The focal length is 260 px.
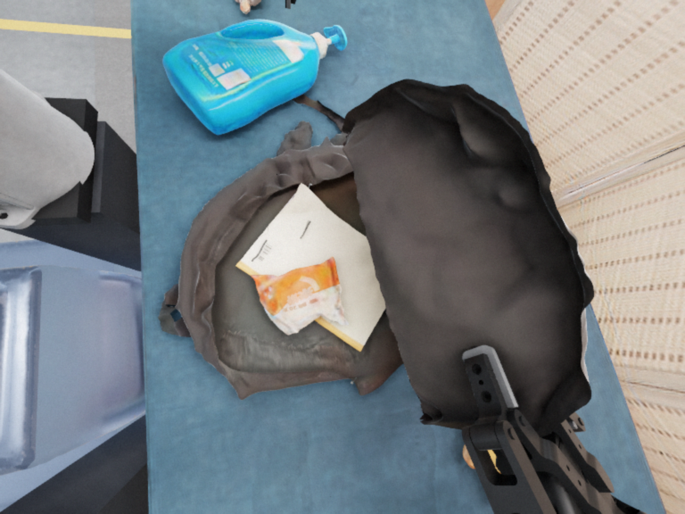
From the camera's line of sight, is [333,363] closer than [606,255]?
Yes

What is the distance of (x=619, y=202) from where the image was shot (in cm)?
55.1

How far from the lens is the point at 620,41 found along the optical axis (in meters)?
0.476

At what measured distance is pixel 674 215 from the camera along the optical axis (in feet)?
1.519

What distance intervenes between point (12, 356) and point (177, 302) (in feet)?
0.745

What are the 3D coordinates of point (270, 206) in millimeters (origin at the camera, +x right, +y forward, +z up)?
(-107, 389, 75)

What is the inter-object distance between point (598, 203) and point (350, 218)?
595mm

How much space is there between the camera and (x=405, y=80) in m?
0.197

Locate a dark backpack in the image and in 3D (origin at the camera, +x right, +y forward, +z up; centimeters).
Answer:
[394,153], at (4.6, 22.9, 9.0)

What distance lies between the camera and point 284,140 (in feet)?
1.349

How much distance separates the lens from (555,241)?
16.0 centimetres

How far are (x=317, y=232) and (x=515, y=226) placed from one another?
263mm

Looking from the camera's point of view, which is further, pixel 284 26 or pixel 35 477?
pixel 35 477

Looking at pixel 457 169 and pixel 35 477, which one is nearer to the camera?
pixel 457 169

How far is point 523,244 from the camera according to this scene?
0.175 metres

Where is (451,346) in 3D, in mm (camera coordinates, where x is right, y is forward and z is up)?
(85, 203, -69)

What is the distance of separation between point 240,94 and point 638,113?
2.355ft

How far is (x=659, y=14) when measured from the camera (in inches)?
16.86

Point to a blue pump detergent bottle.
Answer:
(266, 61)
